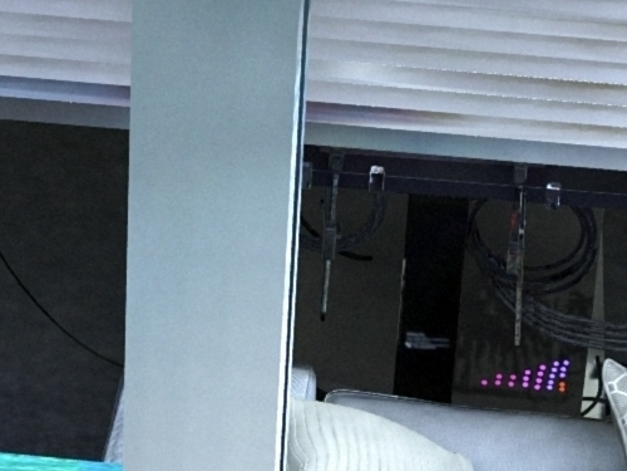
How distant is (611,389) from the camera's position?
4.420m

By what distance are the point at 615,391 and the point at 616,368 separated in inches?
1.61

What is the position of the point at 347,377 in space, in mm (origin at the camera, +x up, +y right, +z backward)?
(-208, 50, -5089)

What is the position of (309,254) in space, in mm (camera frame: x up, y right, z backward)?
(-27, -6, -5037)

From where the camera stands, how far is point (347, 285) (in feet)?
16.403

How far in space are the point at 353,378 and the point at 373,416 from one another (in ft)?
2.457

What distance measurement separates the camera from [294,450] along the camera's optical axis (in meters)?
4.286

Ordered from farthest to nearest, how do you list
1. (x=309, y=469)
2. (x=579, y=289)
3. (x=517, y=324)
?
(x=579, y=289)
(x=517, y=324)
(x=309, y=469)

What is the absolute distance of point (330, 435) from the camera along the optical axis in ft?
14.011

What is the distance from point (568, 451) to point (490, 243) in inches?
24.02

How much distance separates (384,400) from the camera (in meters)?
4.639

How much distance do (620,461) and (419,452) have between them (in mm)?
347

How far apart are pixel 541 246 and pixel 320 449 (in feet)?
3.023

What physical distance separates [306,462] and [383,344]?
2.665 feet

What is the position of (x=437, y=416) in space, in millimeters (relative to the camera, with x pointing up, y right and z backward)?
(-239, 164, -4602)

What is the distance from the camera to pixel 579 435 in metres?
4.582

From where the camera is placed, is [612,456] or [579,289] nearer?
[612,456]

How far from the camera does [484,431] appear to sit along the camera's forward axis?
4.572 m

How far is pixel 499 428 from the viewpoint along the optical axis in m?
4.580

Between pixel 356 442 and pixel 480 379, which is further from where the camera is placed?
pixel 480 379

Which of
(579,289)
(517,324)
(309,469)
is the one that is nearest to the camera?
(309,469)

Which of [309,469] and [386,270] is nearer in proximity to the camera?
[309,469]

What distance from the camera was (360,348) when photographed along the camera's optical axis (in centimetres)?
505.8
